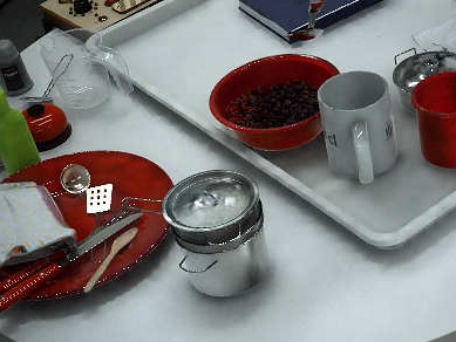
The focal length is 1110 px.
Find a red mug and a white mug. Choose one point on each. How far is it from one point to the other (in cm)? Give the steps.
Red mug: pixel (447, 136), depth ≈ 123.7 cm
White mug: pixel (369, 111), depth ≈ 122.2 cm
Gap across the image ≈ 9.0 cm
Depth gap = 123.7 − 122.2 = 1.5 cm
Total distance = √(gap across the image² + depth gap²) = √(9.0² + 1.5²) = 9.1 cm
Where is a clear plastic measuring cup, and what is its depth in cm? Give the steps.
Location: (76, 53)
Opposite edges: (74, 29), (97, 105)
Span in the image = √((97 − 74)² + (105 − 29)²) = 79 px
Actual span ≈ 10.7 cm
Distance = focal length × actual span / span in the image = 1110 × 10.7 / 79 = 150.3 cm
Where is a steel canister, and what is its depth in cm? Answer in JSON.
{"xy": [250, 268], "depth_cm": 114.9}
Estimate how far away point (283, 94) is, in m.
1.387
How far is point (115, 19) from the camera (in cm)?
160.0
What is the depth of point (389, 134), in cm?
126.2
